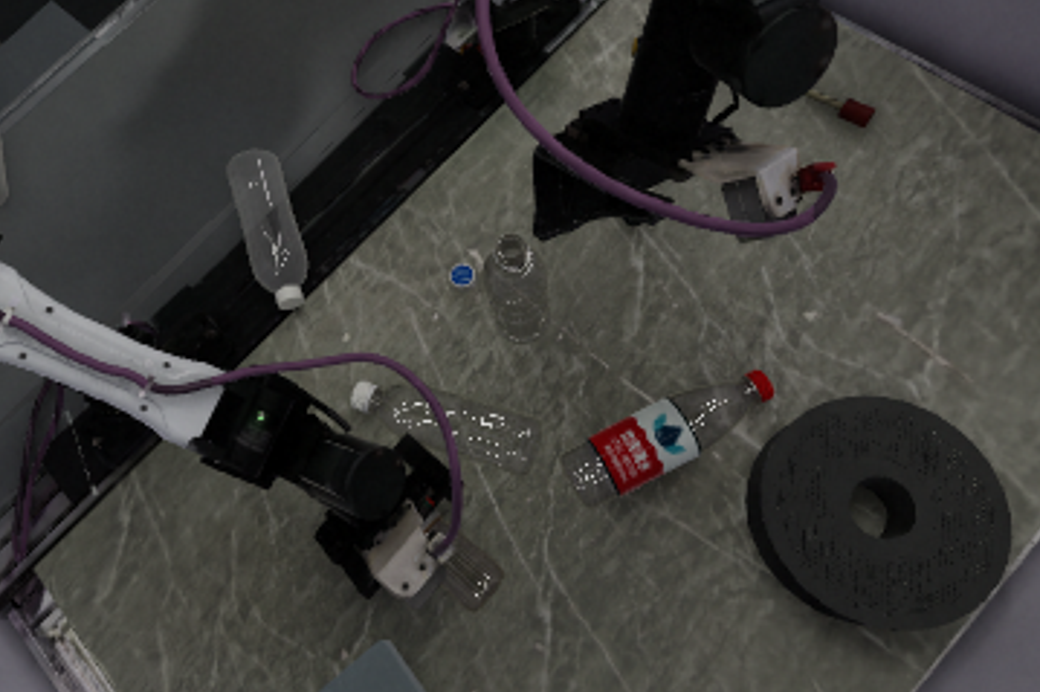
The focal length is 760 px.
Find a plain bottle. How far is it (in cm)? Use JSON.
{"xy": [282, 262], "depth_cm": 85.4}
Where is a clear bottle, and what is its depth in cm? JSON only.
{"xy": [505, 273], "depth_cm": 68.6}
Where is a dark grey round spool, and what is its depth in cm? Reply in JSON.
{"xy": [919, 476], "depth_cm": 66.5}
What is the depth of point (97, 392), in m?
0.521
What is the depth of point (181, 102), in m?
1.043
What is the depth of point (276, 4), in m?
1.073
